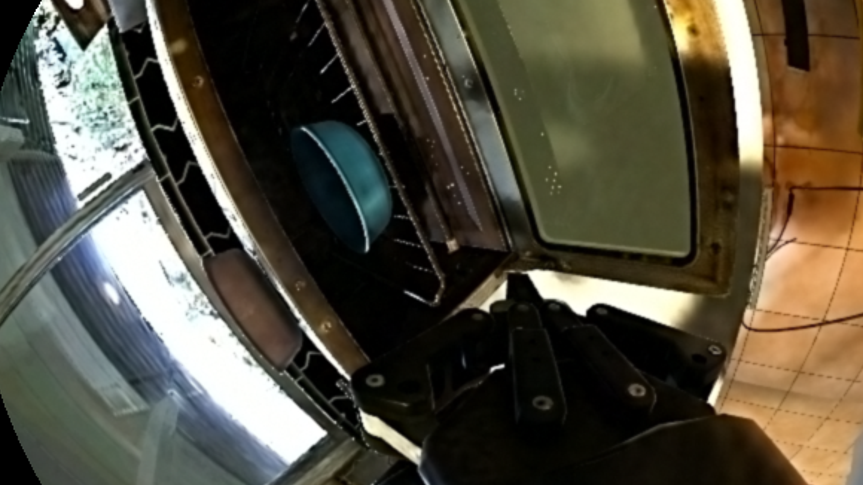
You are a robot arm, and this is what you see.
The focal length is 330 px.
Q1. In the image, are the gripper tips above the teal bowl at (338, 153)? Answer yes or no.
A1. No.

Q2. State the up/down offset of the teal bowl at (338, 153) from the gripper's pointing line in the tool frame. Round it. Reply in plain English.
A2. To bring the jaws onto the teal bowl vertically in the wrist view, the gripper should travel 7 centimeters up.

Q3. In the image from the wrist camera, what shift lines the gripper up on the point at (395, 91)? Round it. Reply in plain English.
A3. To line the gripper up with the point at (395, 91), it should move 9 centimeters to the left and 13 centimeters up.

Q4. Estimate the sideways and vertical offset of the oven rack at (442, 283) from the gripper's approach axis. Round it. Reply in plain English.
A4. The alignment correction needed for the oven rack at (442, 283) in the tool frame is 4 centimeters to the left and 4 centimeters down.

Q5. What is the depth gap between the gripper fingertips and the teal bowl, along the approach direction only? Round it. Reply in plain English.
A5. The approach depth from the fingertips to the teal bowl is about 5 centimeters.

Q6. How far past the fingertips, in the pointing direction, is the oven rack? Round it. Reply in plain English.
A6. In the pointing direction, the distance still to close between the jaws and the oven rack is 9 centimeters.

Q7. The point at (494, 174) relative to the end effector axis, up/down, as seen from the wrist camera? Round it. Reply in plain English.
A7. To bring the jaws onto the point at (494, 174) vertically in the wrist view, the gripper should travel 5 centimeters up.

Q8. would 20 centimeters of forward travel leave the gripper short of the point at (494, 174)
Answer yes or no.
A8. no

